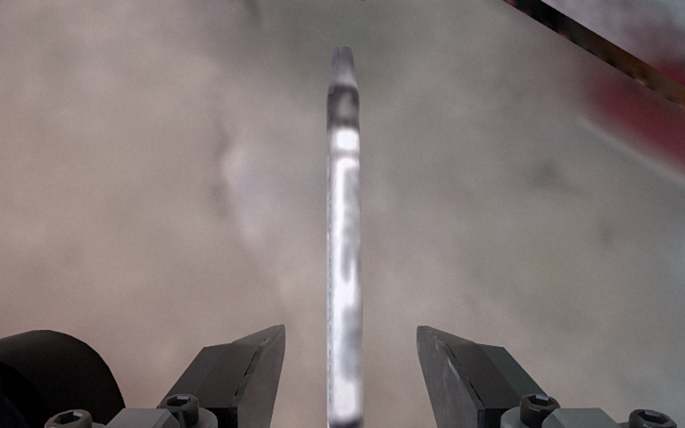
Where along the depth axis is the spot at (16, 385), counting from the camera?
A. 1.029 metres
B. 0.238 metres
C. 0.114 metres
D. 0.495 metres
C. 0.114 metres
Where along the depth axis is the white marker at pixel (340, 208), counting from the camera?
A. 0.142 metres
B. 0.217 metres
A. 0.142 metres
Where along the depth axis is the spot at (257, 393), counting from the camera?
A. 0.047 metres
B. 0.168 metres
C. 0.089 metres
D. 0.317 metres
C. 0.089 metres
